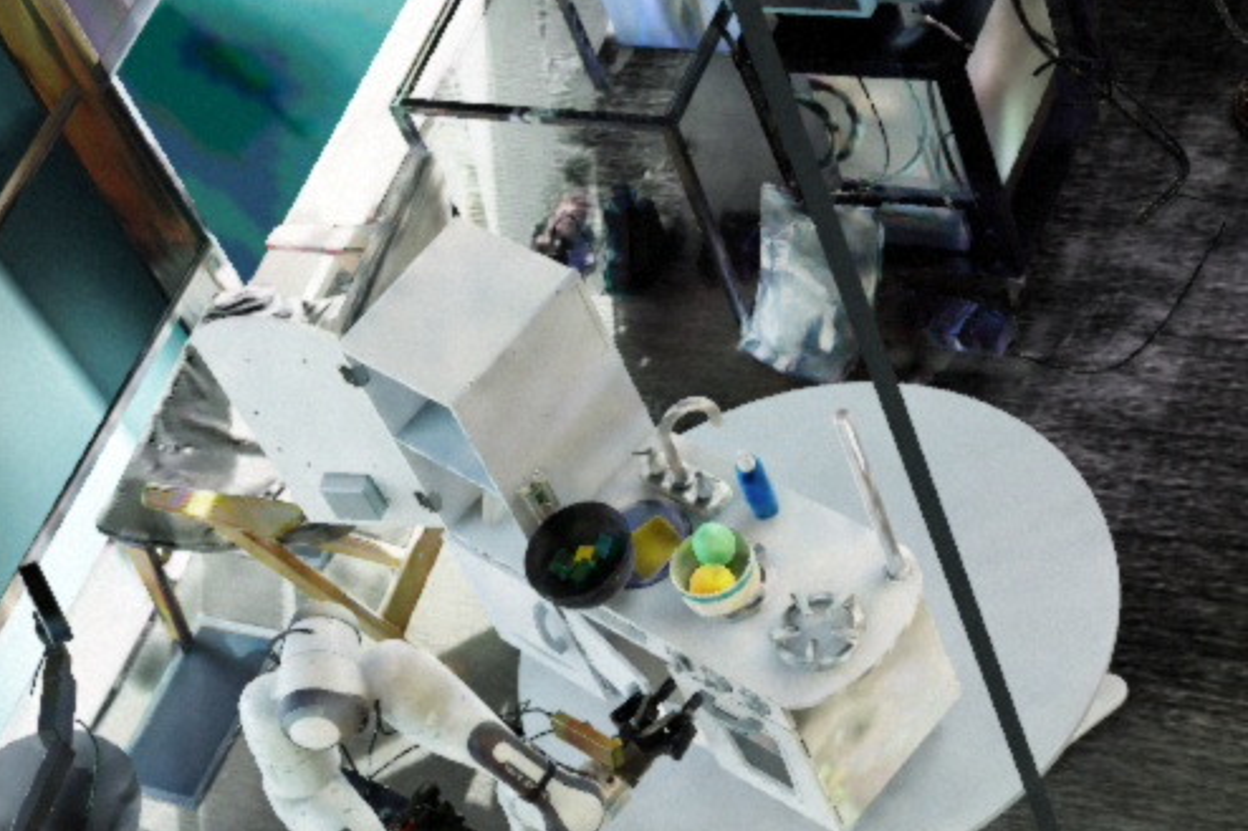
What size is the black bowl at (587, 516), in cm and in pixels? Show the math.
Physical size ≈ 16.9 cm
Edges: (538, 590), (618, 510)
Size in the image = √((618 − 538)² + (590 − 510)²) = 113 px
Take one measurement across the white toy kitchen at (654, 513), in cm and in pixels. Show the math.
Physical size ≈ 108.4 cm
Edges: (344, 336), (962, 690)
Size in the image = √((962 − 344)² + (690 − 336)²) = 712 px
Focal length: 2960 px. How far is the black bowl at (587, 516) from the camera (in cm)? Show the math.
Depth = focal length × physical size / size in the image = 2960 × 16.9 / 113 = 442.7 cm
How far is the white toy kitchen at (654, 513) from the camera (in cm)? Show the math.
Depth = focal length × physical size / size in the image = 2960 × 108.4 / 712 = 450.7 cm
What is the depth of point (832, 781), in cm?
441.1
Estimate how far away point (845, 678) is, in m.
4.184
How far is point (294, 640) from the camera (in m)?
4.027
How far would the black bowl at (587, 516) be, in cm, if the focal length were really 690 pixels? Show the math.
Depth = focal length × physical size / size in the image = 690 × 16.9 / 113 = 103.2 cm
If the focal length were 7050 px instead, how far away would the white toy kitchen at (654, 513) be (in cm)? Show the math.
Depth = focal length × physical size / size in the image = 7050 × 108.4 / 712 = 1073.3 cm
